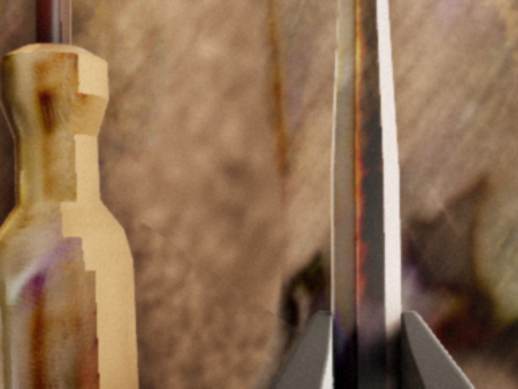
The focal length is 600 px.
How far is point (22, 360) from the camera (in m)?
0.108
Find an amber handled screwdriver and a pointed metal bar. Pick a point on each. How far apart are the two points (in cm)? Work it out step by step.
Amber handled screwdriver: at (67, 291), depth ≈ 11.1 cm
Pointed metal bar: at (357, 155), depth ≈ 10.4 cm
Offset in the image plane ≈ 5.9 cm
Depth offset = 11.1 − 10.4 = 0.7 cm
Distance = √(offset in the image plane² + depth offset²) = √(5.9² + 0.7²) = 5.9 cm
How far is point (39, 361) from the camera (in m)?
0.108
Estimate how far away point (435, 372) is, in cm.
8.4
